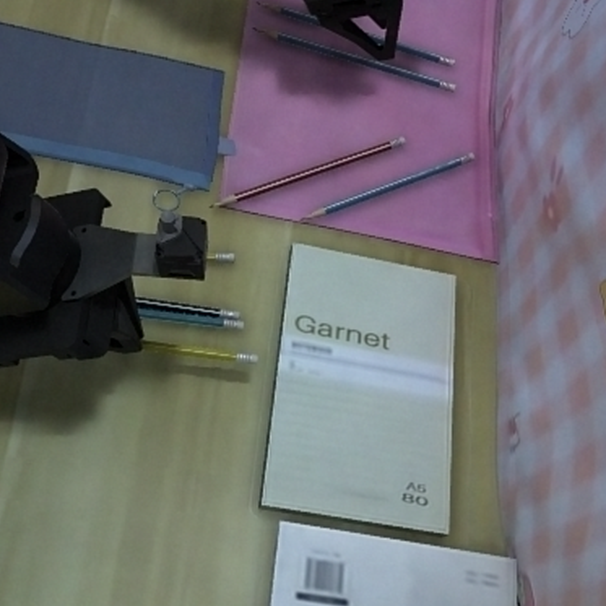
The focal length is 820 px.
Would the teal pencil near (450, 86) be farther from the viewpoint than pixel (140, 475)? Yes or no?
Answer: yes
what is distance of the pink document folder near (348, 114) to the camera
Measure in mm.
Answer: Roughly 724 mm from the viewpoint.
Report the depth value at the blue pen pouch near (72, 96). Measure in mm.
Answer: Close to 664 mm.
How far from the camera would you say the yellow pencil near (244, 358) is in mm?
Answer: Somewhere near 567 mm.
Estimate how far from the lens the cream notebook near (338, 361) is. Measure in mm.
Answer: 606 mm or so.
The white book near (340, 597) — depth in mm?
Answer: About 532 mm.
